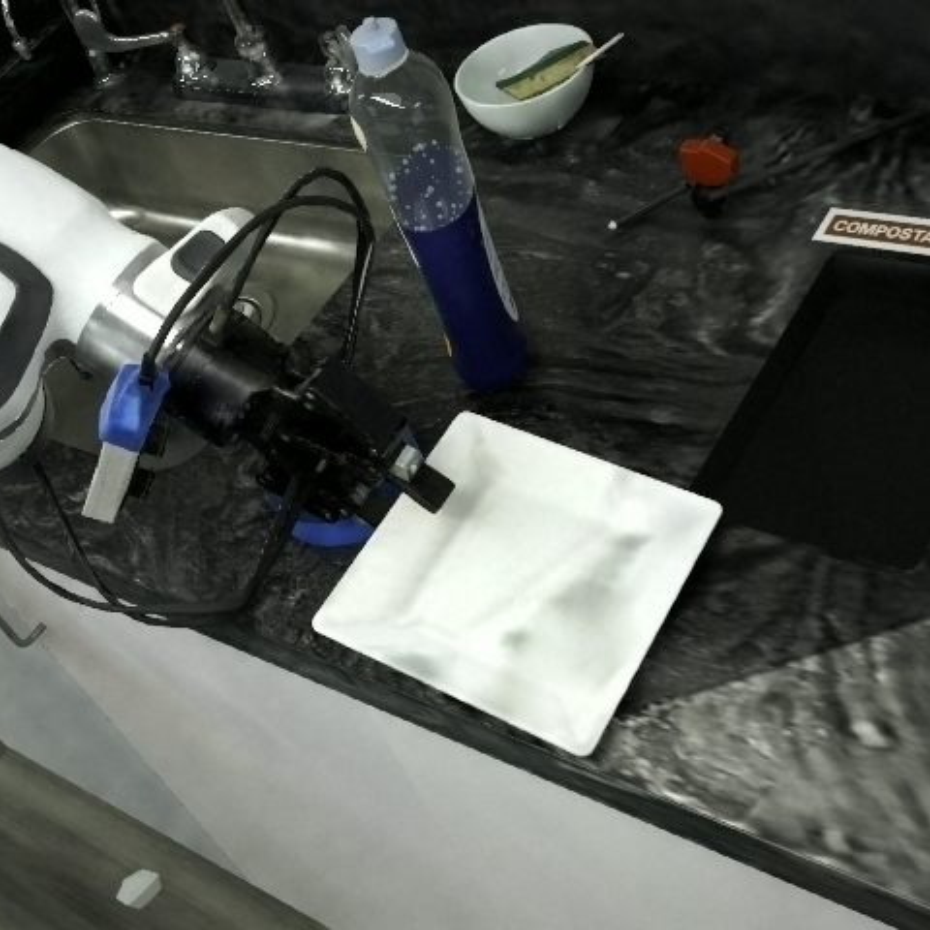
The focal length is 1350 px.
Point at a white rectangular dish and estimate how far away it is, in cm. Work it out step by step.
Location: (557, 622)
Edges: (392, 507), (656, 633)
Apparent span = √((656 - 392)² + (633 - 507)²) = 293 px
Actual span ≈ 17.9 cm
Depth = focal length · actual span / apparent span = 1350 · 17.9 / 293 = 82.5 cm
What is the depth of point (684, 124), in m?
1.083
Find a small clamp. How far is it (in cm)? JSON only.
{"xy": [710, 167], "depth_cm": 95.6}
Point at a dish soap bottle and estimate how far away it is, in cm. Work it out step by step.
Location: (394, 92)
Edges: (393, 216), (476, 188)
Apparent span = √((476 - 393)² + (216 - 188)²) = 88 px
Actual span ≈ 5.5 cm
Depth = focal length · actual span / apparent span = 1350 · 5.5 / 88 = 84.4 cm
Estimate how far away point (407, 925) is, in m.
1.306
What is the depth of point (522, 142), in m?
1.141
